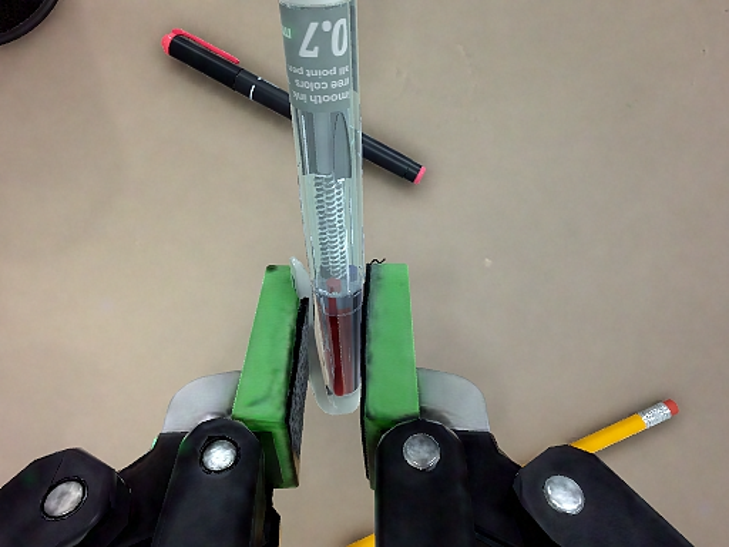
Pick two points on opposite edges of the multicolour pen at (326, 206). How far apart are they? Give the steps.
Physical size ≈ 1.1 cm
Edges: (300, 207), (362, 205)
Size in pixels = √((362 - 300)² + (207 - 205)²) = 62 px
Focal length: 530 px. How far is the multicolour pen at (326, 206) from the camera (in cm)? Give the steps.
Distance from the camera = focal length · physical size / size in pixels = 530 · 1.1 / 62 = 9.4 cm
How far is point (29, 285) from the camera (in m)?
0.241
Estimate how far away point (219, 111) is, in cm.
24.8
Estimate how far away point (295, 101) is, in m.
0.078
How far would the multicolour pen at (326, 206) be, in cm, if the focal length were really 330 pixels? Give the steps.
Distance from the camera = focal length · physical size / size in pixels = 330 · 1.1 / 62 = 5.9 cm
